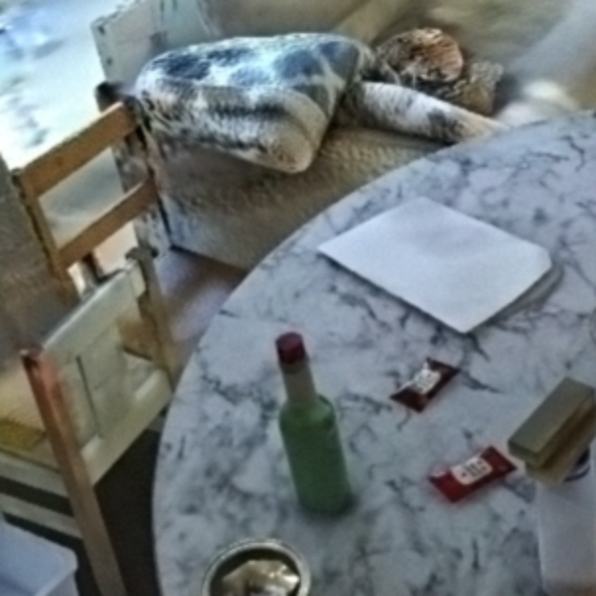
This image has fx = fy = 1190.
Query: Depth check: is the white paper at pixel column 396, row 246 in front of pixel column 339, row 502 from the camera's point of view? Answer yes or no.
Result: No.
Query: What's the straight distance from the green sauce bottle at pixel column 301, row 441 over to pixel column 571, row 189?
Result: 53 cm.
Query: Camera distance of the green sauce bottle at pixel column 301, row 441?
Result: 98 cm.
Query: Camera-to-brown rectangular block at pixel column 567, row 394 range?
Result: 87 cm.
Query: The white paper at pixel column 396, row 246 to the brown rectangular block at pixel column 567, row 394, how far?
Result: 46 cm.
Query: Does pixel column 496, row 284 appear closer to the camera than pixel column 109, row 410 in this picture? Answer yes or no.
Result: Yes.
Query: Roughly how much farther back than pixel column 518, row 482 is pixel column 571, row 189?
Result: 32 cm.
